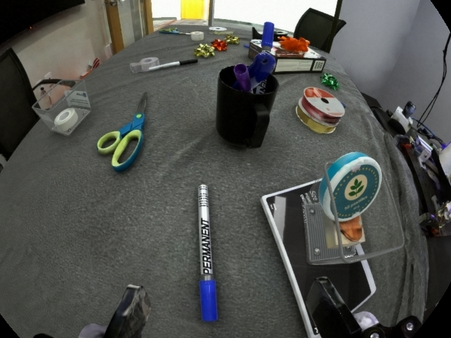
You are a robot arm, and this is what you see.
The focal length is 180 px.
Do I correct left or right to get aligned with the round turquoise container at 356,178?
right
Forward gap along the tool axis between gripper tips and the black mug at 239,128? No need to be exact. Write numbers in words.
seven inches
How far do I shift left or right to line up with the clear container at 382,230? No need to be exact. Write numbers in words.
right by seven inches
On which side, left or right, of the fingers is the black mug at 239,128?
right
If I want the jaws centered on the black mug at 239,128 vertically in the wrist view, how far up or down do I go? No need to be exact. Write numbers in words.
up by three inches
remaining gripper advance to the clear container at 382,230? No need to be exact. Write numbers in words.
two inches
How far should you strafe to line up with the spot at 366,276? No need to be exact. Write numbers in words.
right by seven inches
